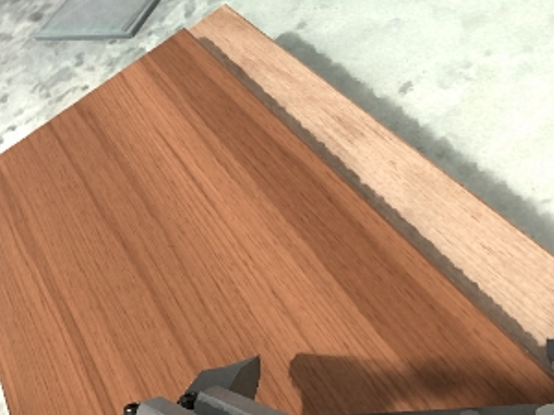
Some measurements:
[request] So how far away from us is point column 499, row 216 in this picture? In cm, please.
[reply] About 24.9 centimeters.
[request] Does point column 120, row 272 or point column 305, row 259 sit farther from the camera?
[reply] Point column 120, row 272 is the more distant one.
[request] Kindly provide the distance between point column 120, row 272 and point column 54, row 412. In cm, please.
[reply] It's about 6.9 centimeters.
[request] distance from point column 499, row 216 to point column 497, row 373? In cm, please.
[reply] Looks like 7.8 centimeters.
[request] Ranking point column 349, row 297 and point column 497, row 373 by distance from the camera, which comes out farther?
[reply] Farther: point column 349, row 297
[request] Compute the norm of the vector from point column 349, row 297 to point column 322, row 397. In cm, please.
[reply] Best guess: 4.2 centimeters.
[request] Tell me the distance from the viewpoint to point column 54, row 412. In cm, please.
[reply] About 26.3 centimeters from the camera.
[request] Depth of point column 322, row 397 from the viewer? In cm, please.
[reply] 21.7 centimeters, roughly.
